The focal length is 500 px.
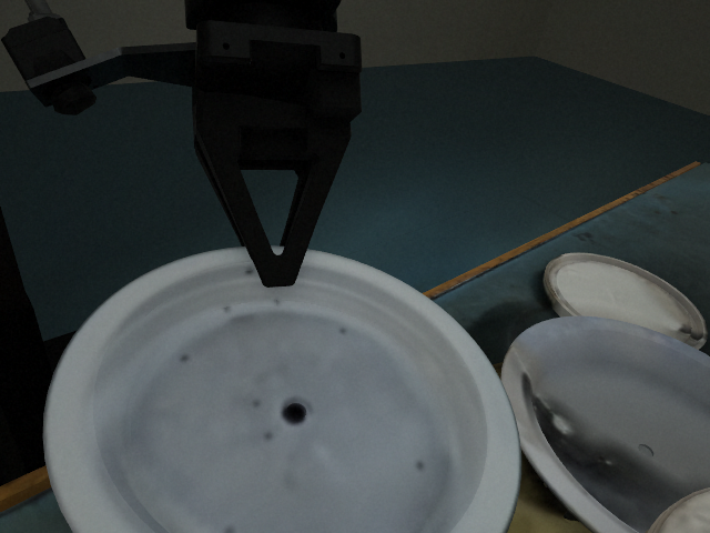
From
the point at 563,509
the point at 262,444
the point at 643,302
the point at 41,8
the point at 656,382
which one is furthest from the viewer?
the point at 643,302

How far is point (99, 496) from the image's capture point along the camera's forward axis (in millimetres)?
135

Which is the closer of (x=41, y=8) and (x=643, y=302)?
(x=41, y=8)

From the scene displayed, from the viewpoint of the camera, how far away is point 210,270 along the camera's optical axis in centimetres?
22.0

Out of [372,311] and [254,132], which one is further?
[372,311]

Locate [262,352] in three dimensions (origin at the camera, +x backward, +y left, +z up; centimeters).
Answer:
(-21.7, 4.0, -3.7)

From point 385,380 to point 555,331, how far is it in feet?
0.452

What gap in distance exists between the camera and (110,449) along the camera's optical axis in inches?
5.91

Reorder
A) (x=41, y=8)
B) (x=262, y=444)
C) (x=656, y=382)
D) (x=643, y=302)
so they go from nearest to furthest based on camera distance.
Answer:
1. (x=262, y=444)
2. (x=41, y=8)
3. (x=656, y=382)
4. (x=643, y=302)

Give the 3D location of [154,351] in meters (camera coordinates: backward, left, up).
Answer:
(-0.200, 0.080, -0.034)

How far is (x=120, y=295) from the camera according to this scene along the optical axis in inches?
7.67

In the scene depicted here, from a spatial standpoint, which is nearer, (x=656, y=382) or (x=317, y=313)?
(x=317, y=313)

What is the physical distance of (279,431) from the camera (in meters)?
0.188

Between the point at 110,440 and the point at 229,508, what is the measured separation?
0.043 metres

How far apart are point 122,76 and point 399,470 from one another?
20.9 cm

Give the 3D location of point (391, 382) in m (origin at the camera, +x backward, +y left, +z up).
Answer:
(-0.221, -0.016, -0.051)

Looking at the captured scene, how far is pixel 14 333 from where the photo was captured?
18.74 inches

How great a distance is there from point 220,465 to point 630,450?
217 millimetres

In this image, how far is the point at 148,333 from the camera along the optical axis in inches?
7.71

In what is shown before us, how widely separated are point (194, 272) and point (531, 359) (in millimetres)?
188

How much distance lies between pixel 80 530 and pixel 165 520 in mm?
30

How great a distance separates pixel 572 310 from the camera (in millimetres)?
368

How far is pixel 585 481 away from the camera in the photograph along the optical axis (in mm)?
247
